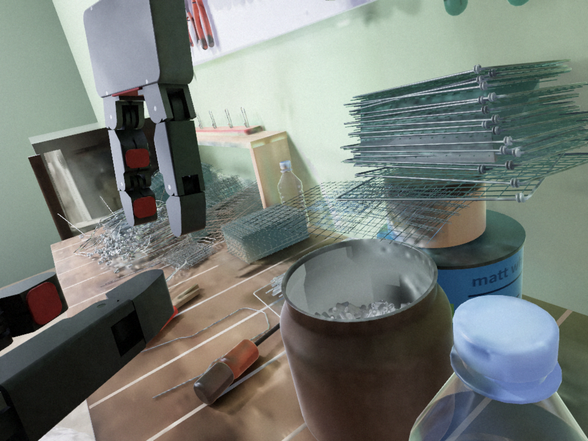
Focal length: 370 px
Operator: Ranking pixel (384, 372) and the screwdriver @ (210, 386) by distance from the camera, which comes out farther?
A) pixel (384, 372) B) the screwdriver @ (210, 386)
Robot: B)
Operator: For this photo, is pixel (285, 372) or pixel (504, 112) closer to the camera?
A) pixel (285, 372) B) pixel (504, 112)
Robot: B)
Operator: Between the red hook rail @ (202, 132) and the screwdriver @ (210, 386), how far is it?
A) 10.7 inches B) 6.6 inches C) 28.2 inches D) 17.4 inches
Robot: C)
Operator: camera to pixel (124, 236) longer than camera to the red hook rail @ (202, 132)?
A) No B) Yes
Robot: A)
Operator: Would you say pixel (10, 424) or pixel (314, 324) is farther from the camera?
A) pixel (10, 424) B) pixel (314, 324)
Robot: B)
